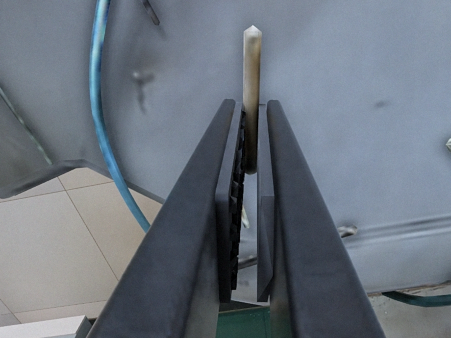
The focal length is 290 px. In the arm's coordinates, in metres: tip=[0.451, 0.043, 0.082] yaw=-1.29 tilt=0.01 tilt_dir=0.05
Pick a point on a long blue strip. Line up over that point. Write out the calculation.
Long blue strip: pixel (103, 15)
Going straight down, the gripper lands at: (251, 108)
Error right in the picture ≈ -0.054 m
Error up in the picture ≈ 0.034 m
Picture right, in the arm's axes = (cos(yaw), sin(yaw)) = (cos(-1.29), sin(-1.29)) = (0.277, -0.961)
Picture up, in the arm's axes = (-sin(yaw), cos(yaw)) = (0.961, 0.277)
Move = error right × picture right + error up × picture up = -0.054 × (0.277, -0.961) + 0.034 × (0.961, 0.277) = (0.018, 0.061) m
New position = tip + move = (0.451, 0.043) + (0.018, 0.061) = (0.469, 0.104) m
Length of the move = √(0.018² + 0.061²) = 0.064 m
Lined up before the move (within 0.02 m)? 0.064 ≥ 0.02, so no
